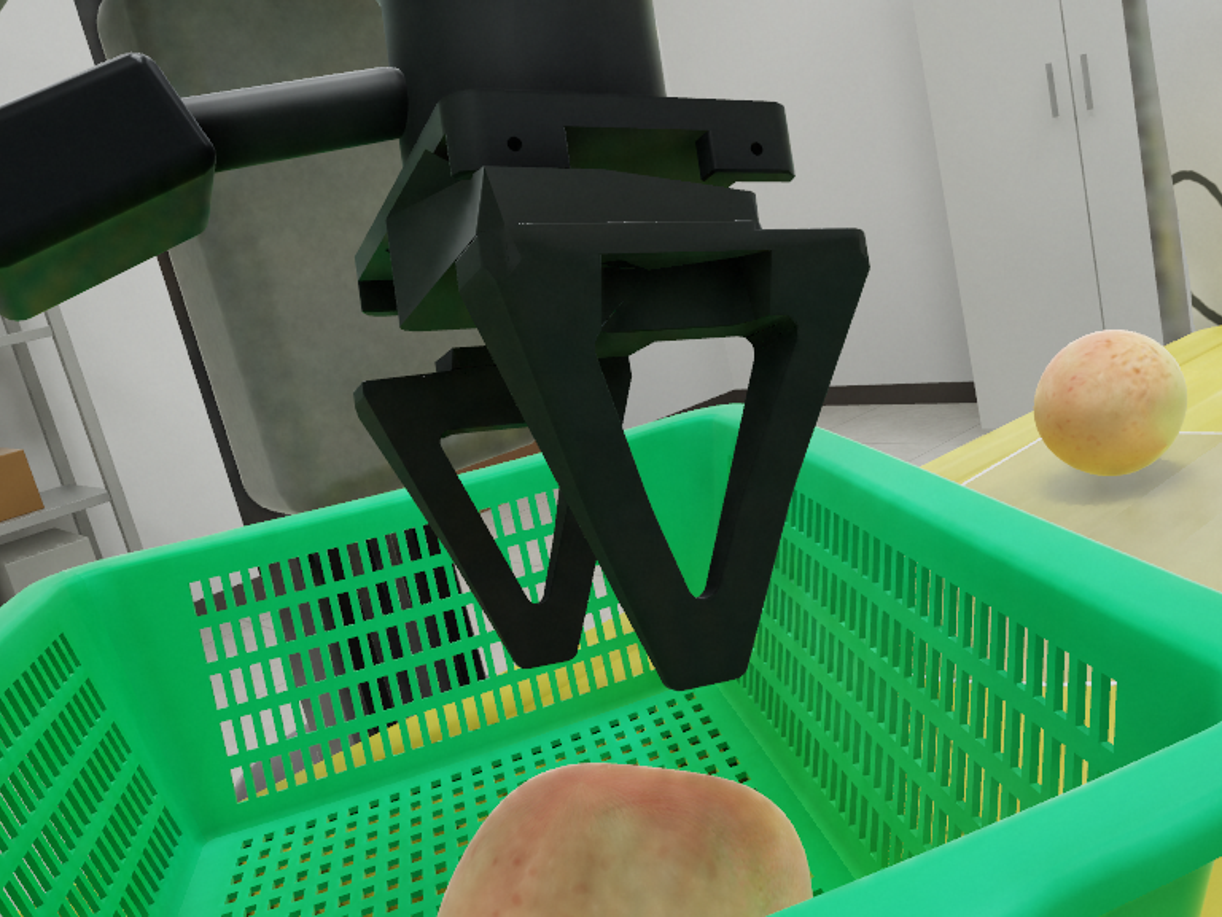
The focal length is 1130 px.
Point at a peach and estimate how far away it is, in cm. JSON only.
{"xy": [1098, 427], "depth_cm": 56.2}
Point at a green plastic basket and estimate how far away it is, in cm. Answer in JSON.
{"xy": [108, 753], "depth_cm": 37.2}
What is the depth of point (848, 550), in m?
0.315
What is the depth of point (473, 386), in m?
0.276
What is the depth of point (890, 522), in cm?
28.8
